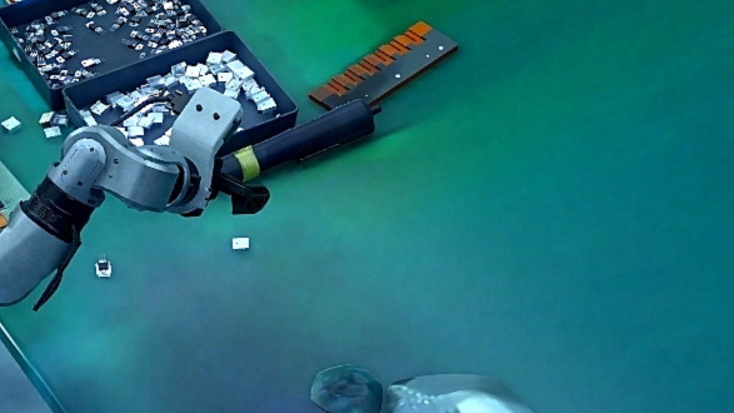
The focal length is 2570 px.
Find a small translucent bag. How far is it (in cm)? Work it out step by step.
Pixel: (336, 398)
Edges: (311, 392), (382, 392)
Size in the image = 382 − 311 = 71 px
Real size ≈ 7.1 cm
Distance from the camera = focal length × real size / size in the image = 2570 × 7.1 / 71 = 257.0 cm
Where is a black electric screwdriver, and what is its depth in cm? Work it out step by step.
Pixel: (250, 163)
Edges: (295, 126), (309, 160)
Size in the image = √((309 − 295)² + (160 − 126)²) = 37 px
Real size ≈ 4.0 cm
Distance from the camera = focal length × real size / size in the image = 2570 × 4.0 / 37 = 277.8 cm
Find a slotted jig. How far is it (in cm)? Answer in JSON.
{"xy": [398, 73], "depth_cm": 292.3}
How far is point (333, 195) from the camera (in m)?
2.789
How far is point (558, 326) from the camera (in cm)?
264.2
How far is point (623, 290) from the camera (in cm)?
267.7
